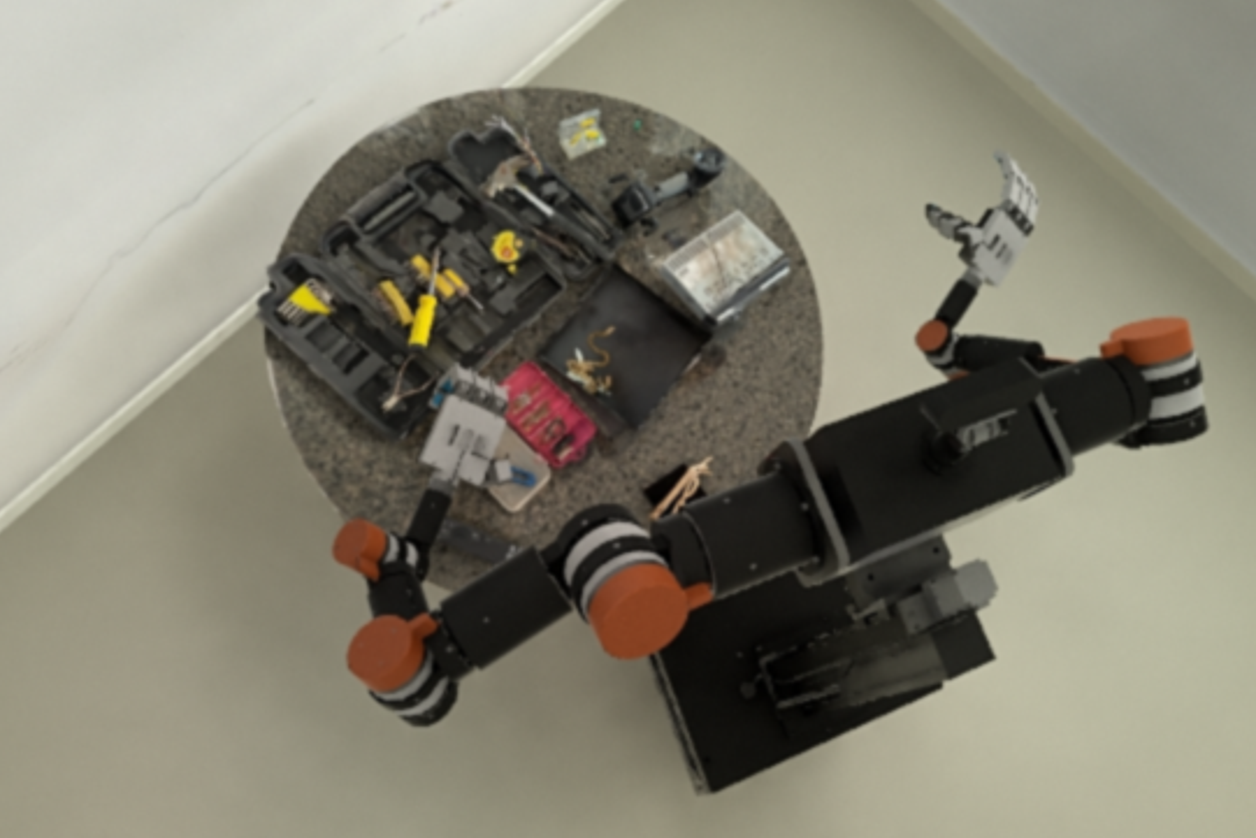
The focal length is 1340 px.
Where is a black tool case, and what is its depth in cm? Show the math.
Pixel: (333, 340)
Edge pixels: (315, 372), (518, 190)
Apparent size = √((518 − 315)² + (372 − 190)²) = 273 px
Physical size ≈ 46.7 cm
Depth = focal length × physical size ÷ apparent size = 1340 × 46.7 ÷ 273 = 229.2 cm
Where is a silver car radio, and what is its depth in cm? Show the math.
Pixel: (697, 279)
Edge pixels: (685, 303), (763, 235)
Apparent size = √((763 − 685)² + (303 − 235)²) = 103 px
Physical size ≈ 19.3 cm
Depth = focal length × physical size ÷ apparent size = 1340 × 19.3 ÷ 103 = 251.1 cm
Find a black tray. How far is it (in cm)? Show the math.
Pixel: (637, 319)
Edge pixels: (573, 308), (675, 384)
Apparent size = √((675 − 573)² + (384 − 308)²) = 127 px
Physical size ≈ 22.4 cm
Depth = focal length × physical size ÷ apparent size = 1340 × 22.4 ÷ 127 = 236.3 cm
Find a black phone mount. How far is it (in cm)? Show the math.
Pixel: (704, 165)
Edge pixels: (613, 211), (710, 182)
Apparent size = √((710 − 613)² + (211 − 182)²) = 101 px
Physical size ≈ 19.6 cm
Depth = focal length × physical size ÷ apparent size = 1340 × 19.6 ÷ 101 = 260.0 cm
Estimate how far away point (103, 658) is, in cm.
262.2
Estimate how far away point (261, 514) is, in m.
2.796
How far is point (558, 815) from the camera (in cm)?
274.7
